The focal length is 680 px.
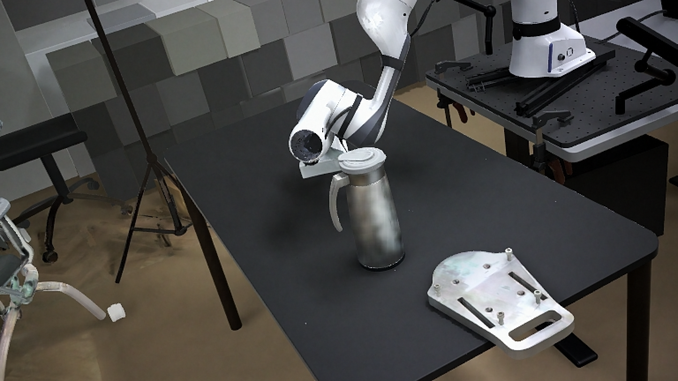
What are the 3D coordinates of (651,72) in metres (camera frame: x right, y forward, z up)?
(0.679, 1.474, 0.256)

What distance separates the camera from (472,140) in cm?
175.2

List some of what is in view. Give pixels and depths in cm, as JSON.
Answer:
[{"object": "grey pitcher lid", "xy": [361, 156], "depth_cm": 127.7}, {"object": "metal plate", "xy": [500, 280], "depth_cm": 122.6}, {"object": "silver metal pitcher", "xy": [370, 236], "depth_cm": 131.7}]

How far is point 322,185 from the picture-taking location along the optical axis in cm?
170.7

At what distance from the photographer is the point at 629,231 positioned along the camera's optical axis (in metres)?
1.31

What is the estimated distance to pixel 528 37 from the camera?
1.71 metres

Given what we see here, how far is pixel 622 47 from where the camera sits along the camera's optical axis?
1941 millimetres

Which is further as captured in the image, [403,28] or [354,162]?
[403,28]

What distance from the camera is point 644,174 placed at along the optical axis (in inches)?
86.94

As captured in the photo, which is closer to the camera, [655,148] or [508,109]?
[508,109]

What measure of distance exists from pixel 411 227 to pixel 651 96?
70.0 cm

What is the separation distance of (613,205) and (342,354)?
54.93 inches

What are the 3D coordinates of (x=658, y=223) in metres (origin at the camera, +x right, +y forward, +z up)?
(1.095, 2.330, -0.114)

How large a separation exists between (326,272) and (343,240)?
11.4cm

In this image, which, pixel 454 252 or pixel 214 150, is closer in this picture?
pixel 454 252

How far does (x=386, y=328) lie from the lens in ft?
3.97

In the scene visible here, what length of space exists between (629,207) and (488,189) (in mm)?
949

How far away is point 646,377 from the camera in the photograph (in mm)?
1440
